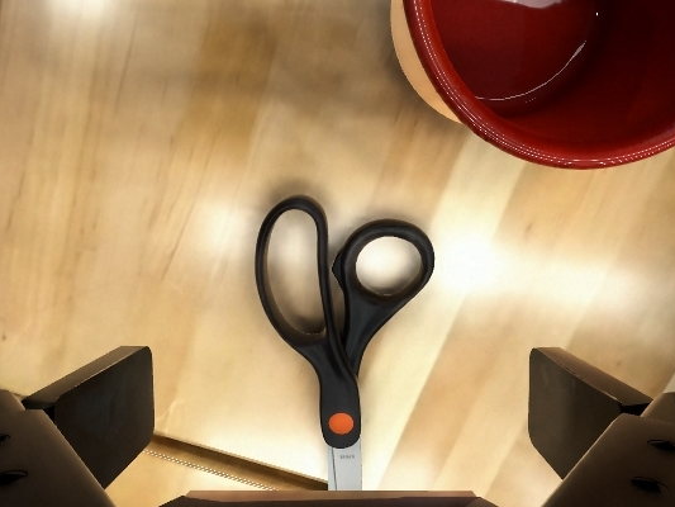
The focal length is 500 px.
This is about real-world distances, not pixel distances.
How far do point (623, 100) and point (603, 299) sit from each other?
0.104 metres

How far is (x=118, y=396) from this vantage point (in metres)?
0.098

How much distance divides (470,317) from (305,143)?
4.00 inches

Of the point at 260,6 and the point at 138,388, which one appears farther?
the point at 260,6

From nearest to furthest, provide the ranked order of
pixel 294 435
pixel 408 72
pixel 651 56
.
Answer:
1. pixel 651 56
2. pixel 408 72
3. pixel 294 435

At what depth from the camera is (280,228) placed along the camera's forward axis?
0.677 ft

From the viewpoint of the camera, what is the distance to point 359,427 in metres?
0.217

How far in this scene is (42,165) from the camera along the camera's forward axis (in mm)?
199

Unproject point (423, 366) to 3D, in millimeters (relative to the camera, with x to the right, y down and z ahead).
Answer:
(39, 51, 225)

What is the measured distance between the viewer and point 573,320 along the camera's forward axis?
0.218 meters

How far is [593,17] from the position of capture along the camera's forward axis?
6.93 inches

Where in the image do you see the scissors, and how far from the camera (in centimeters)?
(342,375), 20.9 centimeters

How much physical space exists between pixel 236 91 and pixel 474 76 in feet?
0.290

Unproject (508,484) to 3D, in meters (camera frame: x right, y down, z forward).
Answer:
(0.083, 0.113, 0.245)

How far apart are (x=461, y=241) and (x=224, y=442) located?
0.473 feet

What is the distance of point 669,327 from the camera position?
21.9 cm

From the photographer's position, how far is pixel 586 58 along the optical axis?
17.9 cm

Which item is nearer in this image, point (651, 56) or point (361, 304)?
point (651, 56)
